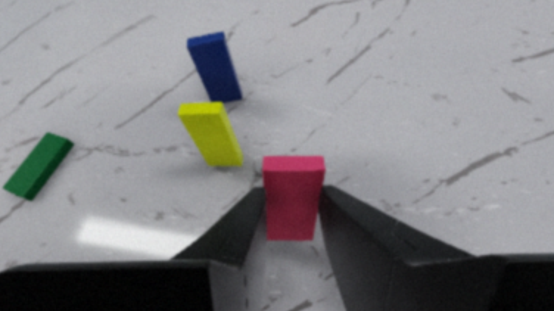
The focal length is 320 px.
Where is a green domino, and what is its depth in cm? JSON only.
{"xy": [21, 177], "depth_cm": 19.1}
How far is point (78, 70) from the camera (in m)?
0.245
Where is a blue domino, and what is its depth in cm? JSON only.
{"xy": [217, 53], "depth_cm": 16.5}
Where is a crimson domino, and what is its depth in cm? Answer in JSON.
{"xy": [295, 198], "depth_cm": 10.9}
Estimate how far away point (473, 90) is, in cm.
16.7
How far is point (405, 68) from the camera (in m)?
0.183
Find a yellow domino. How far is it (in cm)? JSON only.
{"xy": [220, 142], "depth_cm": 15.4}
